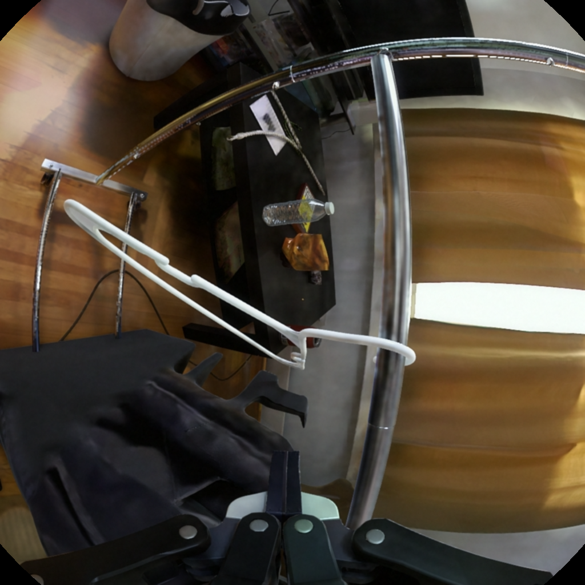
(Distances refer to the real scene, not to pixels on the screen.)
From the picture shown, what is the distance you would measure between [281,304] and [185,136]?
0.81m

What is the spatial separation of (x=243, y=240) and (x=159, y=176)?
48.0cm

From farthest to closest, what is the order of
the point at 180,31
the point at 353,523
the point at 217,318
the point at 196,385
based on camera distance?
the point at 180,31 > the point at 196,385 > the point at 217,318 > the point at 353,523

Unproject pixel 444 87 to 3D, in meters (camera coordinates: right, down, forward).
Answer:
(0.727, -0.978, 0.853)

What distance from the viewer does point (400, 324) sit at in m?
0.19

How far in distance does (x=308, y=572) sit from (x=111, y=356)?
62.9 cm

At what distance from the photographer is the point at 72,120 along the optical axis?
50.4 cm

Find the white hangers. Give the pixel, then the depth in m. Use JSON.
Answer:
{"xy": [85, 219], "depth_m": 0.161}

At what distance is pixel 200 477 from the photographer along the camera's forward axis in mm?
234

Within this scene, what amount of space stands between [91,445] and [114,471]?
2.30 inches

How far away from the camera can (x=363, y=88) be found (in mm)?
1064

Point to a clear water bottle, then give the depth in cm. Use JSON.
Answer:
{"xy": [291, 215], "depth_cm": 66.3}

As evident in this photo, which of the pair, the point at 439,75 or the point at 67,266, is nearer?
the point at 67,266

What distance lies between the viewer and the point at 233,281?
970 mm

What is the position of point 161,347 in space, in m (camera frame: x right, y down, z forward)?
(-0.337, 0.141, 0.620)

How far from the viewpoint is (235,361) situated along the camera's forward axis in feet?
4.16

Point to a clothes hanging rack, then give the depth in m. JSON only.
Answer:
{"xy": [354, 58], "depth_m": 0.217}

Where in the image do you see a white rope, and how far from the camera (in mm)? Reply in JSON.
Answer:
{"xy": [239, 135], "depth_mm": 568}

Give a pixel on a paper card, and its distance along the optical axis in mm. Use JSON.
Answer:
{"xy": [264, 105], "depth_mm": 660}

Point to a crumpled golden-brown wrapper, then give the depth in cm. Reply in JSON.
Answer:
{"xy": [308, 248], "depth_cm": 78.1}

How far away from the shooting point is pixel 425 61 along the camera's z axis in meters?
0.78

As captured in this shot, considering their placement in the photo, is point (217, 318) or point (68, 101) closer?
point (217, 318)

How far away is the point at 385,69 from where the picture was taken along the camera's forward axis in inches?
7.87
